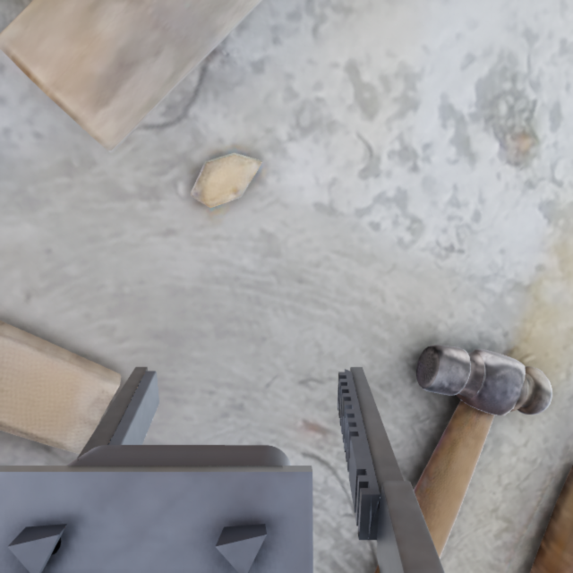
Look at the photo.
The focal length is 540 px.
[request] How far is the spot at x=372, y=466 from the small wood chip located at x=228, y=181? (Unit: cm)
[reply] 16.4 cm
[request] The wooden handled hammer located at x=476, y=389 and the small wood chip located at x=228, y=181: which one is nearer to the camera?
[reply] the small wood chip
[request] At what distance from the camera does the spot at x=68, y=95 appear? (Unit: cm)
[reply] 21.1 cm
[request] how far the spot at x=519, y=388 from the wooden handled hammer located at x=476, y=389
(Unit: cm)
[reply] 2.4 cm
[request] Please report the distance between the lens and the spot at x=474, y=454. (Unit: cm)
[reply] 29.9 cm
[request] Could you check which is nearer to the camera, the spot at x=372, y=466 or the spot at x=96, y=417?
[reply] the spot at x=372, y=466
